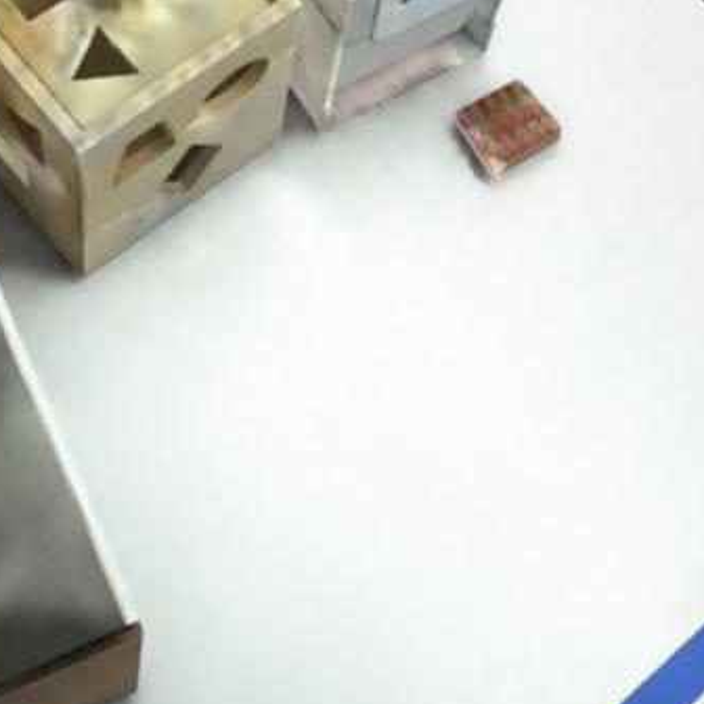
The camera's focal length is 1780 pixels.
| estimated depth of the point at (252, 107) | 937 mm |
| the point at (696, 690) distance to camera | 917 mm |
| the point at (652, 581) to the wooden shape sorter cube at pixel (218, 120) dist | 326 mm |
